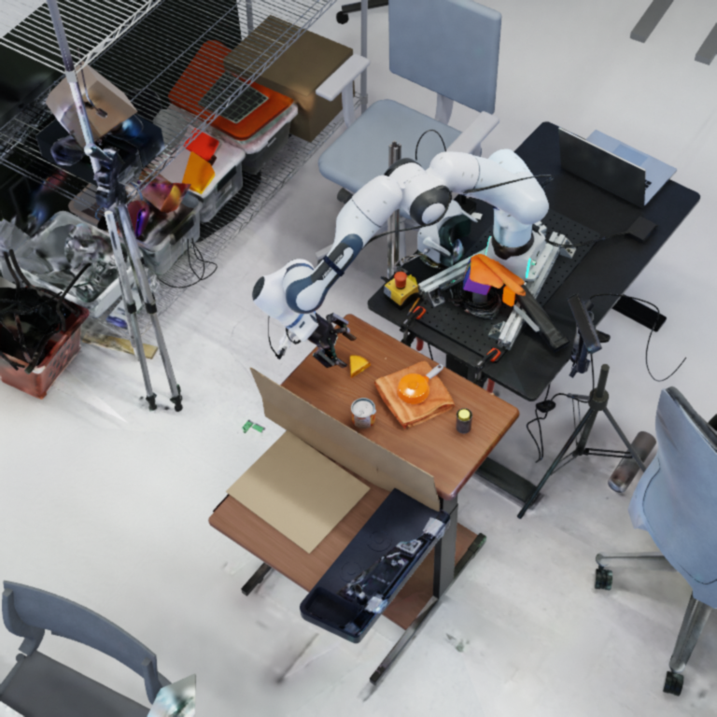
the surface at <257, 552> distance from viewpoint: 3.41 m
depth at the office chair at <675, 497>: 3.37 m
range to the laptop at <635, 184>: 3.92 m
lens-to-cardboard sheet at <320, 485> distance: 3.52 m
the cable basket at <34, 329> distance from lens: 4.34 m
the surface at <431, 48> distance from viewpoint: 4.37 m
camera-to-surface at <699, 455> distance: 3.09 m
